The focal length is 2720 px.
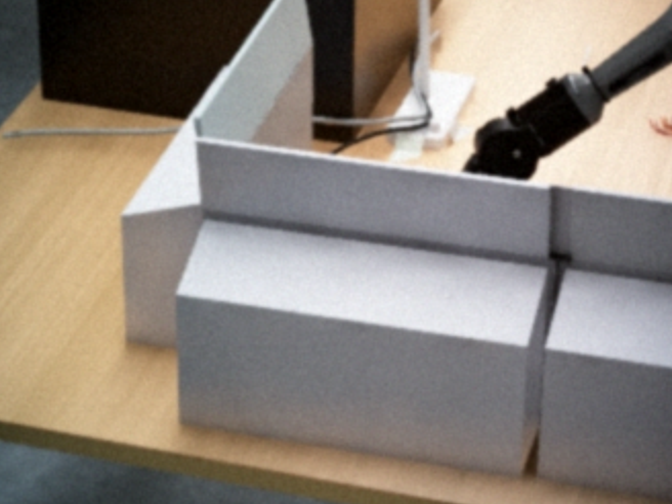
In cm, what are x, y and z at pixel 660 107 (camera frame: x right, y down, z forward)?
(38.7, -17.2, 325.4)

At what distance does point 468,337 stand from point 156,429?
0.34 meters

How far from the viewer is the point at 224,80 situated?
269.5 centimetres

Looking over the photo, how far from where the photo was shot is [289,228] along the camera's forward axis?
2.63m

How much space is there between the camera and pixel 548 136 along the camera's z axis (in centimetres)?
264.4

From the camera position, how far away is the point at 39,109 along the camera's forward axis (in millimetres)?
3232

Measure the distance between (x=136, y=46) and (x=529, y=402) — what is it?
82.7 centimetres

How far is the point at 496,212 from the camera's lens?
100.32 inches

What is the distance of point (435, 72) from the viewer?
3.28m

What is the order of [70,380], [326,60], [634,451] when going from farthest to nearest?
[326,60], [70,380], [634,451]

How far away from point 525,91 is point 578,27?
0.638ft

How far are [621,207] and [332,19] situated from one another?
2.209ft

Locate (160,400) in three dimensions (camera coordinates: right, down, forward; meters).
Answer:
(-0.173, 0.147, 2.695)

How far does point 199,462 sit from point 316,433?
116 millimetres

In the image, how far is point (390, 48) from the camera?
326.7cm

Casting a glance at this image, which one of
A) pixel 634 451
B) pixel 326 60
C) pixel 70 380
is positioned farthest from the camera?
pixel 326 60

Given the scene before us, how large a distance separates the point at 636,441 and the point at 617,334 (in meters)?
0.10

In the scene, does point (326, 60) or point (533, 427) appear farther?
point (326, 60)

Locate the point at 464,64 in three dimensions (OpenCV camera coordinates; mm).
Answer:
(157, -230, 3348)

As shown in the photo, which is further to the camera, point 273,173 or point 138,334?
point 138,334

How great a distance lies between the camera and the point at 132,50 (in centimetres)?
318.2

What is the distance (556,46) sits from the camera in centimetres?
339.5

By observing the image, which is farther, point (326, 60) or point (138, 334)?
point (326, 60)
